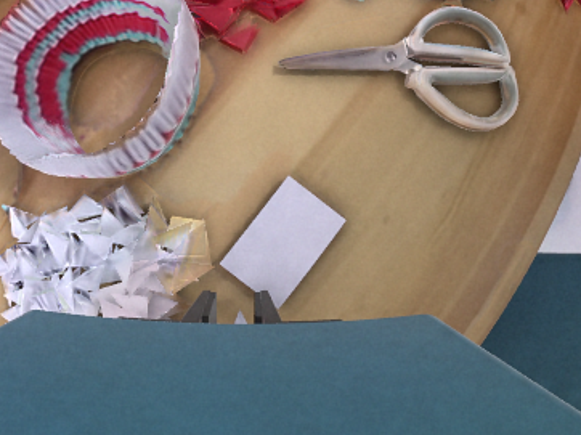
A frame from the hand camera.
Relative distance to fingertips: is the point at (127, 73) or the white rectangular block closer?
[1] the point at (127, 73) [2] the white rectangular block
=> [2]
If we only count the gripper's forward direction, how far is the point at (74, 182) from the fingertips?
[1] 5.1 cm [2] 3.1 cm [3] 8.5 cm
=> [2]
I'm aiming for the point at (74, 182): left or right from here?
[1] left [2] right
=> [1]
